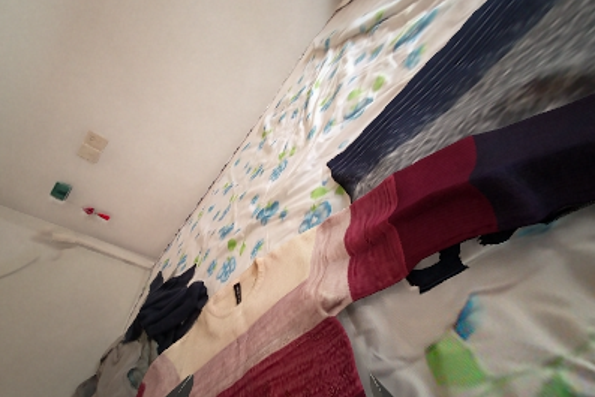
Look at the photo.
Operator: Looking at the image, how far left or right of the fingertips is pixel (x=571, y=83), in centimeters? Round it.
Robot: Best guess: 30 centimeters to the right.
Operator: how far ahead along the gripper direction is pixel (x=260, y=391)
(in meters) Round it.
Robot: 0.19 meters or so.
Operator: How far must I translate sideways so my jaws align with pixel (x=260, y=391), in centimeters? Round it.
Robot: My estimate is 4 centimeters to the left.
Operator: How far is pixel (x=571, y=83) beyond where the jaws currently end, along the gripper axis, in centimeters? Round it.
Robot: Pixel (x=571, y=83) is 10 centimeters ahead.
